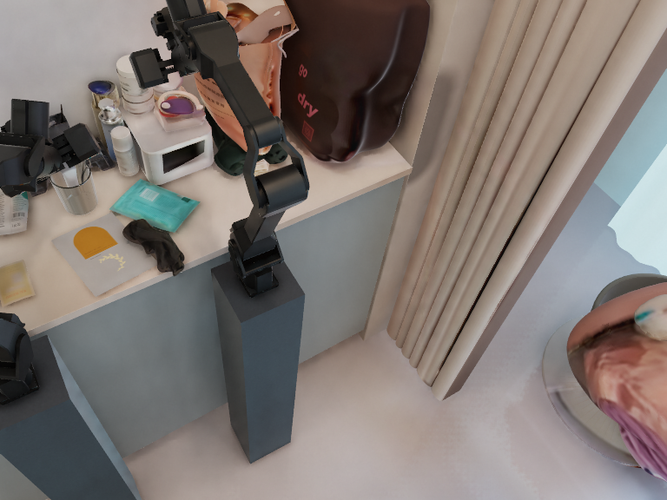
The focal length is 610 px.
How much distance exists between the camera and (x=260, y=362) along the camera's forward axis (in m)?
1.35

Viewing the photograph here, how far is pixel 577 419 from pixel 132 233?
157.8 cm

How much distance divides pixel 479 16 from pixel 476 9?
0.03 meters

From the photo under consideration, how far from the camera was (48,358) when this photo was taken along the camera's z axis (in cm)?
108.5

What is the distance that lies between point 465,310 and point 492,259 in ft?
0.79

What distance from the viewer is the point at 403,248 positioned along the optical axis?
69.34 inches

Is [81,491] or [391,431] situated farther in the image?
[391,431]

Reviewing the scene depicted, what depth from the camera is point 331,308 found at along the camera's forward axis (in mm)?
1818

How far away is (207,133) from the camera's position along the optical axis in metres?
1.31

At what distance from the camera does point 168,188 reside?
1.34m

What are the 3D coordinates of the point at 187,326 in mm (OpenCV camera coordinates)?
(-343, 180, 1432)

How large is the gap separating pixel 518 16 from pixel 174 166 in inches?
29.62

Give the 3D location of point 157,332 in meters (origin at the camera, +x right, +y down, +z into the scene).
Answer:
(-0.398, 0.187, 1.380)

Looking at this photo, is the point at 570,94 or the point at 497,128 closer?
the point at 570,94

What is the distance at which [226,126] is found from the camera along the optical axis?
132.3cm

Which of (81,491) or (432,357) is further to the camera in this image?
(432,357)

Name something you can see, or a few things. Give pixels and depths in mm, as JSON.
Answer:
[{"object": "teal wipes packet", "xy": [155, 202], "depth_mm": 1291}, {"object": "black cloth", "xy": [159, 246], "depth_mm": 1197}, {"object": "small yellow sachet", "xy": [10, 279], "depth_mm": 1163}, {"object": "purple rounded teardrop", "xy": [177, 105], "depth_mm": 1290}]

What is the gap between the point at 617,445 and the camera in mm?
1993
